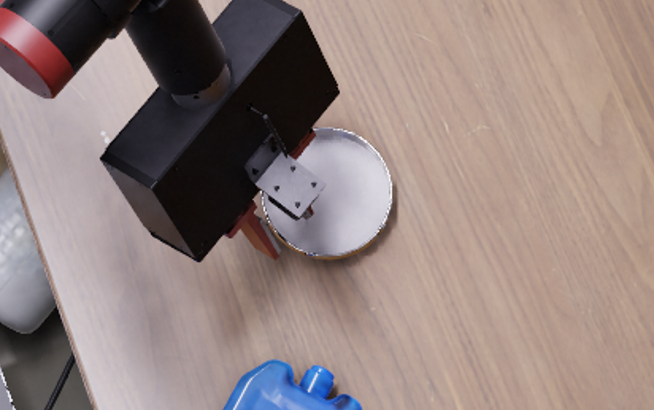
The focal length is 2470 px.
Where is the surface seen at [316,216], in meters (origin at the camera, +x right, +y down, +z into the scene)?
(-0.007, 0.008, 1.596)

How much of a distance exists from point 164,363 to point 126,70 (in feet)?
0.66

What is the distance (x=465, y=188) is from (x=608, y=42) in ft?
0.47

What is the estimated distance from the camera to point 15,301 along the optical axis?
7.745 ft

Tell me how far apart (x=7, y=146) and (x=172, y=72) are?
257 millimetres

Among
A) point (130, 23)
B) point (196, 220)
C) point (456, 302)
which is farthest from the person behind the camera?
point (456, 302)

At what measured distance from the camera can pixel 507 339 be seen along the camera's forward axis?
157.7cm

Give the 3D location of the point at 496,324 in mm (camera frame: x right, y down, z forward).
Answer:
(108, 77, 1580)

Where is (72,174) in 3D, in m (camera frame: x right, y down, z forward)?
(-0.165, -0.020, 1.602)

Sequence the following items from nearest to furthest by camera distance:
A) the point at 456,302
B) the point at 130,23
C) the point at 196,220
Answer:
1. the point at 130,23
2. the point at 196,220
3. the point at 456,302

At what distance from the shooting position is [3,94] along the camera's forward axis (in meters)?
1.62

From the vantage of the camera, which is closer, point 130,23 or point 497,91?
point 130,23

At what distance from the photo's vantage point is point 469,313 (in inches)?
62.28

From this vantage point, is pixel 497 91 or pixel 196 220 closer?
pixel 196 220

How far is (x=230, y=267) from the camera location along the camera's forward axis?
5.204ft

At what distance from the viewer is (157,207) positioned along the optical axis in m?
1.43

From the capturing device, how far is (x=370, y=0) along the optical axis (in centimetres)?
164.6

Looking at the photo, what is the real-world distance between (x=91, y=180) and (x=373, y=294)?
0.20 metres

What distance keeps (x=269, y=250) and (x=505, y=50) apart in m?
0.22

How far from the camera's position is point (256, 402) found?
1534mm

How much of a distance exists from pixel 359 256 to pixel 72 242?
0.607ft

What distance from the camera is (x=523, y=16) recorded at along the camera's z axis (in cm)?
164.6

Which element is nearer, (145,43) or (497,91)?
(145,43)
